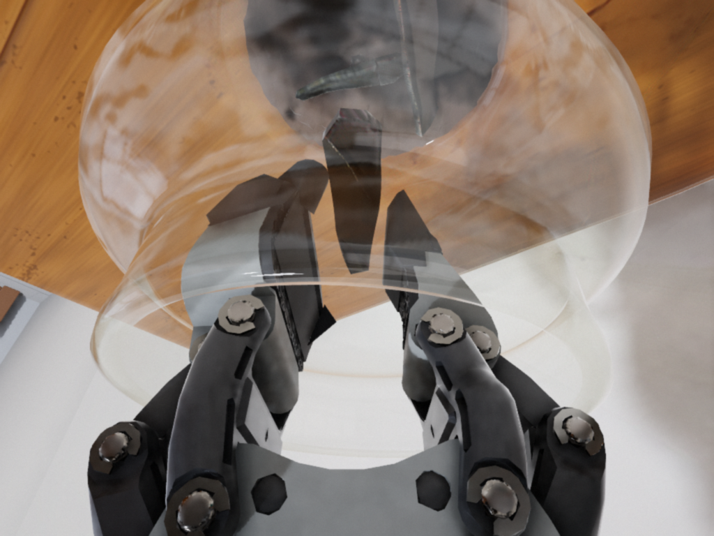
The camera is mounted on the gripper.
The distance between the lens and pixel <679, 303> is 0.254 m.
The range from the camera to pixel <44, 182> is 0.273 m.
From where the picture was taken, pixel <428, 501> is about 0.062 m away.
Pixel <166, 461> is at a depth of 0.077 m.
